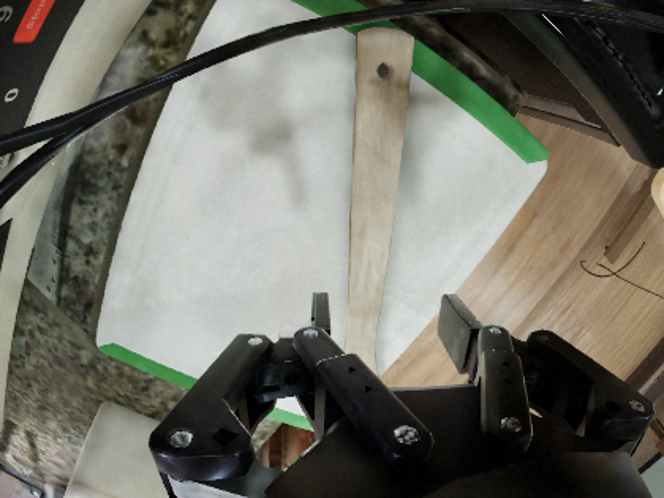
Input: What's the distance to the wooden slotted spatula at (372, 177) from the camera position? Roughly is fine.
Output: 18 cm.
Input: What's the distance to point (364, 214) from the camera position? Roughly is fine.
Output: 19 cm.
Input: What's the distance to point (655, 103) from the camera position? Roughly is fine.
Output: 13 cm.
